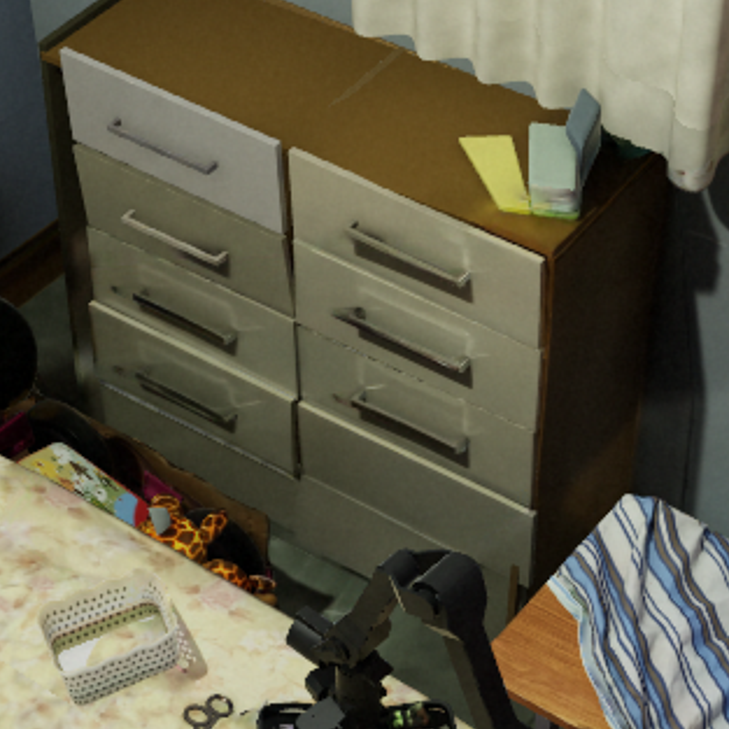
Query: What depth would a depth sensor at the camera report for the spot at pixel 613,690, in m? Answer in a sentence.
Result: The distance between the camera and the spot at pixel 613,690 comes out to 2.75 metres.
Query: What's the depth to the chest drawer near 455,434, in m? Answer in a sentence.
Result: The chest drawer near 455,434 appears at a camera distance of 3.57 metres.
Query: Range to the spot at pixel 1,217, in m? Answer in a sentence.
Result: The picture puts the spot at pixel 1,217 at a depth of 4.42 metres.
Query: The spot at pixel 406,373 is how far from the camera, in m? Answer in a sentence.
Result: The spot at pixel 406,373 has a depth from the camera of 3.56 metres.
